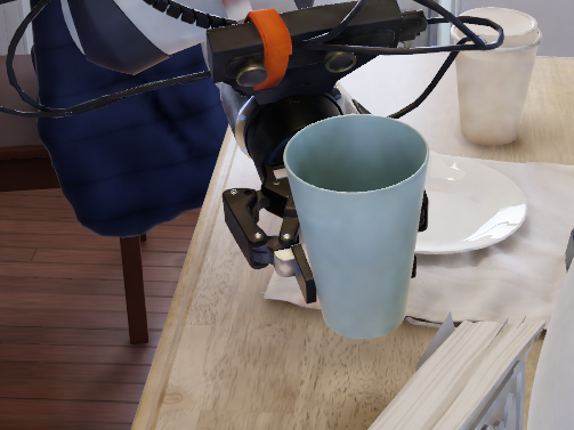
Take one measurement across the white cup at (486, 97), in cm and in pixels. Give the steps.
Real span ~ 6.7 cm
Edge pixels: (458, 99), (527, 95)
Apparent span = sqrt((527 - 458)**2 + (99 - 95)**2) = 69 px
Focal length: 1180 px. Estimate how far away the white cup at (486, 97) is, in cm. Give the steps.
Depth = focal length * real span / apparent span = 1180 * 6.7 / 69 = 114.6 cm
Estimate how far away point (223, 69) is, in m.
0.828
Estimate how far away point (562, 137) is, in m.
1.201
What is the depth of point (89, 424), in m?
2.135
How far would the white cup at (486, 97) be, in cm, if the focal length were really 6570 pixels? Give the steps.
Depth = focal length * real span / apparent span = 6570 * 6.7 / 69 = 638.0 cm
